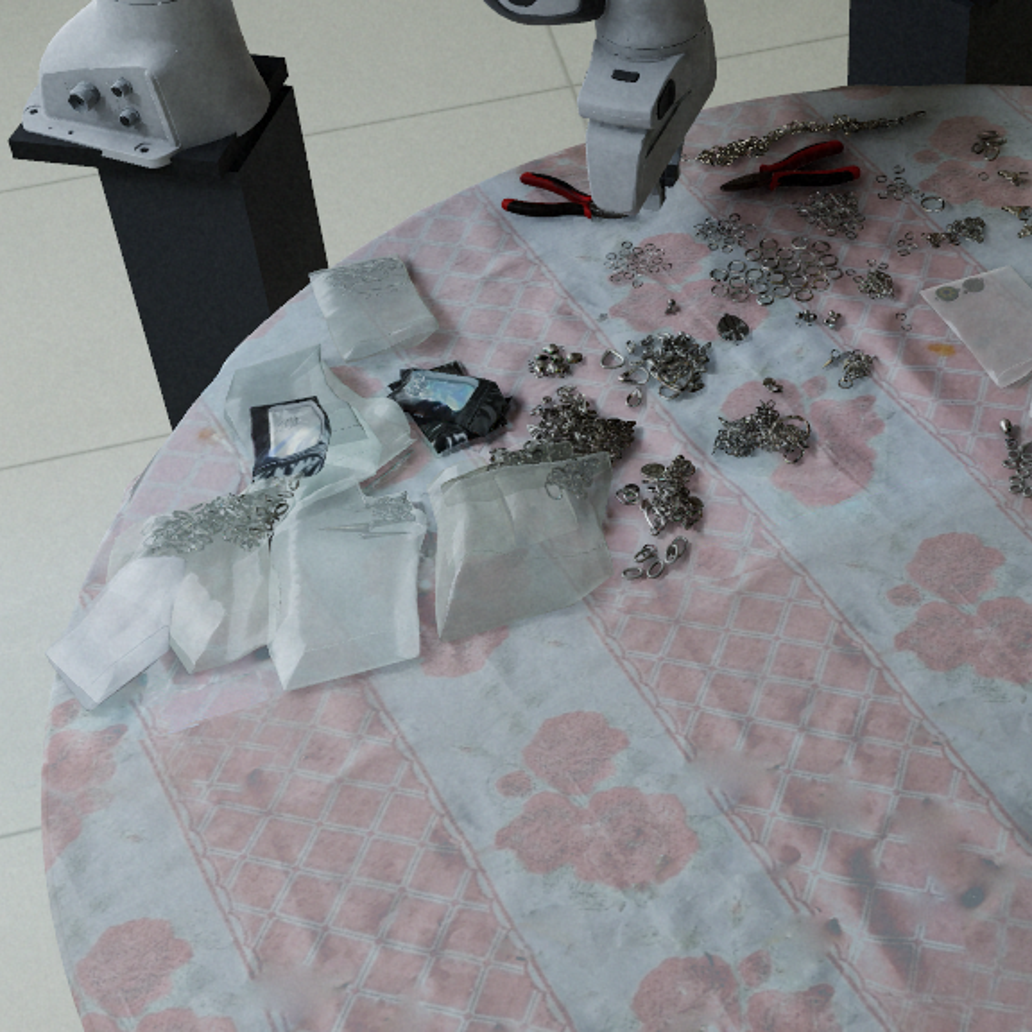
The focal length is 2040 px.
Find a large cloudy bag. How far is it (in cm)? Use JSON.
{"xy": [520, 545], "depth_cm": 143.0}
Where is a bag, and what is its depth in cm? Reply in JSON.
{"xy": [110, 663], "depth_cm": 139.2}
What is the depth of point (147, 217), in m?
1.886
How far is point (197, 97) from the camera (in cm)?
179.7
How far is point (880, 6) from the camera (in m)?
2.029
